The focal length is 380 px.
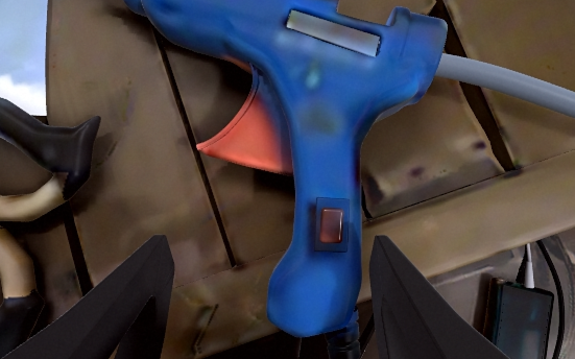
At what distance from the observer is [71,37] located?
0.14 meters

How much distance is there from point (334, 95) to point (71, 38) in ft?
0.34

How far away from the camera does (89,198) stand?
0.14m

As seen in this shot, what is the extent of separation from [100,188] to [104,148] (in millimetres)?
14

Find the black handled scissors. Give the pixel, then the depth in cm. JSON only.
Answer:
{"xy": [58, 148], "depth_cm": 12.6}

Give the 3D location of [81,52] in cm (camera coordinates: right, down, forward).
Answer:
(-7.6, -4.7, 14.2)

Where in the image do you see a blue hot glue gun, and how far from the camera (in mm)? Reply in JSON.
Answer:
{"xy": [351, 64], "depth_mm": 107}

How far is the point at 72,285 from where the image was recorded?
133 millimetres

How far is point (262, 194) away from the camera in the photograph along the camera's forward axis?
13.5cm

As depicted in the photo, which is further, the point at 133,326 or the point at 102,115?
the point at 102,115

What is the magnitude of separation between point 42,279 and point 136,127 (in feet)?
0.20

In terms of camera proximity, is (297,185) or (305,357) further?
(305,357)

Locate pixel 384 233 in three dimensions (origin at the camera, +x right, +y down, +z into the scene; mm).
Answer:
(34, 19, 132)

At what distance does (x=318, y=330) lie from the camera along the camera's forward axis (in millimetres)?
105

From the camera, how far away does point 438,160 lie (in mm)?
137

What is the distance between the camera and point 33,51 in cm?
14.0

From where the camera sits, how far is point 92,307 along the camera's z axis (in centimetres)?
7.0

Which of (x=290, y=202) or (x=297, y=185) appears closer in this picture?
(x=297, y=185)

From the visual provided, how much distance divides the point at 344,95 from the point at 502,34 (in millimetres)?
76

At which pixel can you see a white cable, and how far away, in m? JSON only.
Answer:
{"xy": [529, 274], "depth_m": 0.437}
